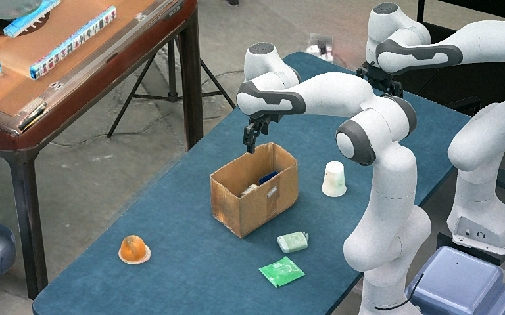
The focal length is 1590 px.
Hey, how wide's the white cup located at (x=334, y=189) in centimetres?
around 6 cm
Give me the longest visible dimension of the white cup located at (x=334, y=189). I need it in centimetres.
around 11 cm
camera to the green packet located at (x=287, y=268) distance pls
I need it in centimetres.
around 448 cm
